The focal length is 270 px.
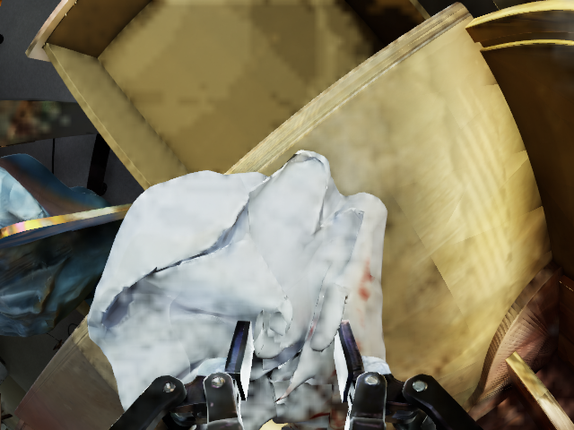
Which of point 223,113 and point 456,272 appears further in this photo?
point 223,113

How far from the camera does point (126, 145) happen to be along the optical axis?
9.54 inches

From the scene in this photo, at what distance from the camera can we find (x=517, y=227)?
0.201 meters

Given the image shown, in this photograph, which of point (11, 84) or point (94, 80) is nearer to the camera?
point (94, 80)

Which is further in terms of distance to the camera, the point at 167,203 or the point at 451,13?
the point at 451,13

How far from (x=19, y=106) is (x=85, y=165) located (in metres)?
0.629

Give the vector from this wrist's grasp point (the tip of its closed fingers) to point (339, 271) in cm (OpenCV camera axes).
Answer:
(2.5, -3.2, 0.9)

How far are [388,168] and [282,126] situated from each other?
8.0cm

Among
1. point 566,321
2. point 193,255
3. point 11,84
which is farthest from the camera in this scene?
point 11,84

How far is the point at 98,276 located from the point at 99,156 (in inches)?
25.89

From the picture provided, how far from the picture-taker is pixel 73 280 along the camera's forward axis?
0.307 m

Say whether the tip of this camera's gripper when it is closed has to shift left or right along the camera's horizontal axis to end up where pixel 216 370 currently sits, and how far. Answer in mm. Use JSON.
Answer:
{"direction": "left", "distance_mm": 33}

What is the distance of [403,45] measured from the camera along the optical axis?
6.28 inches

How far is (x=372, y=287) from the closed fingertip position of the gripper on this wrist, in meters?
0.048

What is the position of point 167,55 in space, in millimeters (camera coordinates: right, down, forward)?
(-160, -214, 300)

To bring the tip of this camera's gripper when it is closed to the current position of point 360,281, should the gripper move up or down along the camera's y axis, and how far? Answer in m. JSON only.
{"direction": "up", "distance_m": 0.028}

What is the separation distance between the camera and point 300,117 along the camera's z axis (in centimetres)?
17.6

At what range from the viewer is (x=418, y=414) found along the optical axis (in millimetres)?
87

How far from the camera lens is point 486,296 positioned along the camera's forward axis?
0.222 meters

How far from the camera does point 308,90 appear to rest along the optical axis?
31.9cm

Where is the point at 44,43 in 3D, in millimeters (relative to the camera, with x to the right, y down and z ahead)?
(-283, -200, 184)

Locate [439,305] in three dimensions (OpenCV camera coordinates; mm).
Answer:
(143, 86, 222)

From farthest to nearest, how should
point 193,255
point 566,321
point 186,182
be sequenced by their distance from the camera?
point 566,321 → point 186,182 → point 193,255

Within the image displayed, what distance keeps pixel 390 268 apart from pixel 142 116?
13.69 inches

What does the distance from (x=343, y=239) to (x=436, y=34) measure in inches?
6.78

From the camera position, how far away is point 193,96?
31.8 centimetres

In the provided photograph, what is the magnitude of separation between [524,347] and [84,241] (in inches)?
24.84
